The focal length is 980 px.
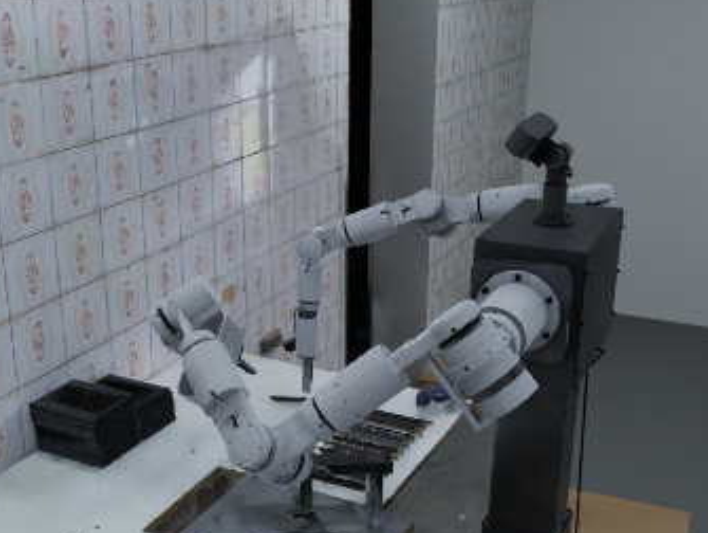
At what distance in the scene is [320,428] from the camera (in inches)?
54.12

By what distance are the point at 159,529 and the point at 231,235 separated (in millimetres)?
937

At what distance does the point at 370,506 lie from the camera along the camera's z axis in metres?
1.729

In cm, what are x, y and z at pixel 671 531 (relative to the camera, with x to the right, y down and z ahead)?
(81.4, 68.8, 258.7)

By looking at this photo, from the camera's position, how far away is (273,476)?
1396 mm

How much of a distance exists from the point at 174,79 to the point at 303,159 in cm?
73.5

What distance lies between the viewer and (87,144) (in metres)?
2.032

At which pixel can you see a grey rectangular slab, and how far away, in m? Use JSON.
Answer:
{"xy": [246, 510], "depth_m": 1.793}

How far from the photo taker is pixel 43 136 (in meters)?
1.904

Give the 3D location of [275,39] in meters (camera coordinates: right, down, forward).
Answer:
(-0.221, -0.627, 2.711)

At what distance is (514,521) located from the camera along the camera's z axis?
1799 mm

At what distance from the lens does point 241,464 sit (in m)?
1.357

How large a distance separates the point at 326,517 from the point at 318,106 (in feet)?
5.092

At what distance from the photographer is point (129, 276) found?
87.79 inches

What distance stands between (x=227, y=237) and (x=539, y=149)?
3.903ft
